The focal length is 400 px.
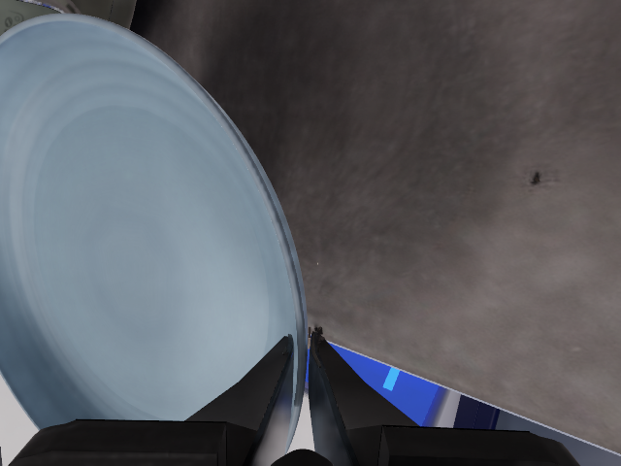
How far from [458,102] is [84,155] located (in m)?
0.174

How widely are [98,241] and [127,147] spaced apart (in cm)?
5.0

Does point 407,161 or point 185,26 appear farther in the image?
point 185,26

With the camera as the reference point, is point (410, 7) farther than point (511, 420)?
No

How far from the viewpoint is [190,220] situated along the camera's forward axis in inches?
6.06

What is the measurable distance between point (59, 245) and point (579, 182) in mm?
245

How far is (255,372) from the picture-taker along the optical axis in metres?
0.099

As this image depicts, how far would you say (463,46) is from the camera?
7.42 inches

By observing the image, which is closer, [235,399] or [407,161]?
[235,399]

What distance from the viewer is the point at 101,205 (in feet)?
0.578

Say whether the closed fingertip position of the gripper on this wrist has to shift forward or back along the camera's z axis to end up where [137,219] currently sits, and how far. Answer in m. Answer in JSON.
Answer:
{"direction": "forward", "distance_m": 0.036}

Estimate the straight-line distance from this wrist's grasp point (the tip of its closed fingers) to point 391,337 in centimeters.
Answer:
12.4

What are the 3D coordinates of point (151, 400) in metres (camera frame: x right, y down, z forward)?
(-0.075, 0.080, 0.191)

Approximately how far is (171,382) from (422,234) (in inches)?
5.72

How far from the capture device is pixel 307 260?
25.9cm

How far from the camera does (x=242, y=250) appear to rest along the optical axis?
14.6 centimetres

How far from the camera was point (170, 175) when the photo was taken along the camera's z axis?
0.154 meters

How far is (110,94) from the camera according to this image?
0.158 metres

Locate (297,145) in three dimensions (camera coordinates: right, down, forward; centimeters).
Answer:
(-0.8, -5.4, 24.4)

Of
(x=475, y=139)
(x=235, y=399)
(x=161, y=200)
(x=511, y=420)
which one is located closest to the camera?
(x=235, y=399)

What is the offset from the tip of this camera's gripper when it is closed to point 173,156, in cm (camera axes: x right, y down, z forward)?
(-4.9, -6.7, 2.0)

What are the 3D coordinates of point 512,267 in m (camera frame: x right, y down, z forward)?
(0.100, 0.017, 0.199)

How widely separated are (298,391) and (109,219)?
11.6 centimetres

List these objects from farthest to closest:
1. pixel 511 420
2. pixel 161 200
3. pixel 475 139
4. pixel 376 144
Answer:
pixel 511 420 > pixel 376 144 > pixel 475 139 > pixel 161 200

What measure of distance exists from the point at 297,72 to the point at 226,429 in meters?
0.216

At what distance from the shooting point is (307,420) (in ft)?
0.929

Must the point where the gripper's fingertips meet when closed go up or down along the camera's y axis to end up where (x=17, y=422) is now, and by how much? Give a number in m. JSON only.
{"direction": "down", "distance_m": 0.212}
